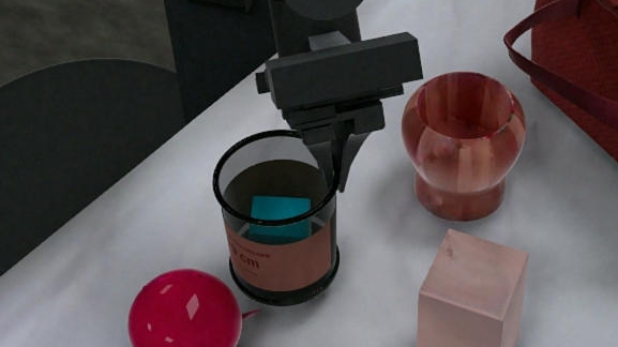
true width of the reddish-brown rounded vessel: 0.090 meters
